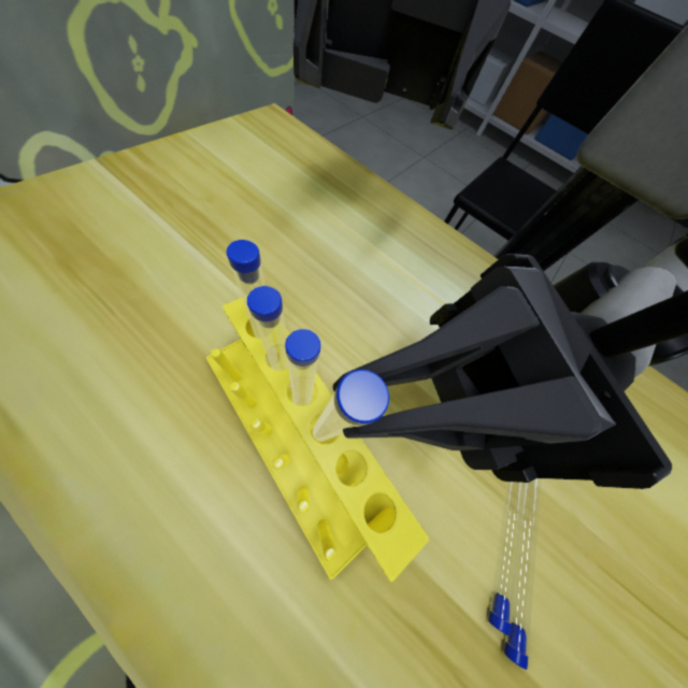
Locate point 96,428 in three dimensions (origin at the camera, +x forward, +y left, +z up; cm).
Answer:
(22.8, 22.9, -7.8)

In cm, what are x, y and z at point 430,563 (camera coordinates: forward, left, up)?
(22.5, -7.9, -20.0)

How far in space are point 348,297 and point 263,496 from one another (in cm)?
24.0

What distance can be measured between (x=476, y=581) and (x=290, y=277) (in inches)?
14.70

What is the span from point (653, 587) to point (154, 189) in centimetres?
74.7

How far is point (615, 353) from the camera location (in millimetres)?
106

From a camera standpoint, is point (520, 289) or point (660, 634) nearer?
point (520, 289)

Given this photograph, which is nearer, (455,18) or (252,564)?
(455,18)

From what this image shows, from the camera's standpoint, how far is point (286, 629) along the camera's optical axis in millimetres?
194

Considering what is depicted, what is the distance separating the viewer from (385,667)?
194 mm

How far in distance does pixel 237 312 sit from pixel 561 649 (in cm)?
40.3

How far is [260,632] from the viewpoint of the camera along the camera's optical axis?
0.191 m

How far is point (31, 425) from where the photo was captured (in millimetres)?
221

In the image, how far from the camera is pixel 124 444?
22.6 cm

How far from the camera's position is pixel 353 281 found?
1.118 ft

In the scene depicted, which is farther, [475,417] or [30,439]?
[30,439]

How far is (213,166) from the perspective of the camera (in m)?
0.390
